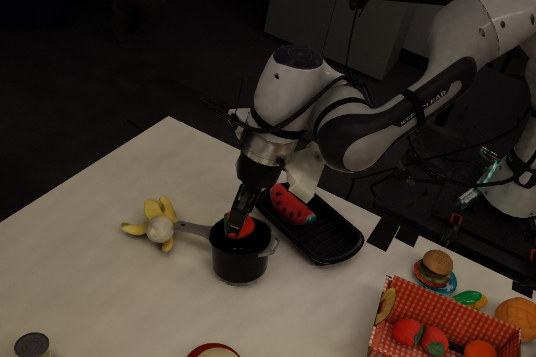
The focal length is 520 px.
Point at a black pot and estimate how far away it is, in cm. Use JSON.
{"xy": [229, 257], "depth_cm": 93.8}
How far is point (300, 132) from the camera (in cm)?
81.0
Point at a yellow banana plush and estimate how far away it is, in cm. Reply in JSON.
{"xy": [160, 224], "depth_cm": 97.5}
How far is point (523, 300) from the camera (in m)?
1.058
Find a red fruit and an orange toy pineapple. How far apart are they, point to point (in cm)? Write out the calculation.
Red fruit: at (434, 348), depth ≈ 96.0 cm
Orange toy pineapple: at (530, 326), depth ≈ 103.1 cm
Gap in the image plane ≈ 20.5 cm
Depth gap = 103.1 - 96.0 = 7.1 cm
Distance = sqrt(gap in the image plane^2 + depth gap^2) = sqrt(20.5^2 + 7.1^2) = 21.7 cm
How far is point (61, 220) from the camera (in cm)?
100.6
